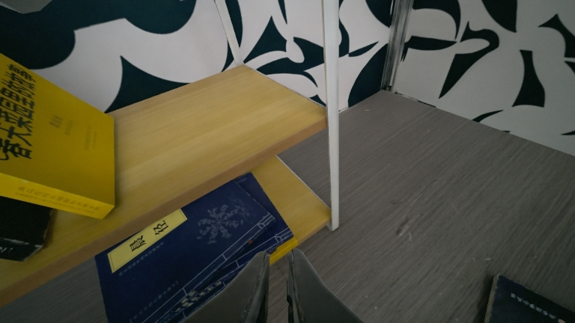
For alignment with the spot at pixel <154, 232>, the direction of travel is left.
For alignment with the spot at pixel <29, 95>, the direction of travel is left.
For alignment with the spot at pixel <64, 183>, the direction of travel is left.
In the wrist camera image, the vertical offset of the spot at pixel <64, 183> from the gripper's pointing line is 2.2 centimetres up.
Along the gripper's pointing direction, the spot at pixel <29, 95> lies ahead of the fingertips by 8.9 centimetres.
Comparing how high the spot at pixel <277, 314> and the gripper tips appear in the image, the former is lower.
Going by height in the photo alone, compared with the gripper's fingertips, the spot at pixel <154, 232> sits higher.
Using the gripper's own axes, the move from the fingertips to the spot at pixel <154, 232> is 16.4 centimetres left, 9.3 centimetres down and 16.0 centimetres forward.
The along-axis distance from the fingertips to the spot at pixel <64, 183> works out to 3.9 centimetres.
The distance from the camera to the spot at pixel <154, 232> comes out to 27.0 centimetres.
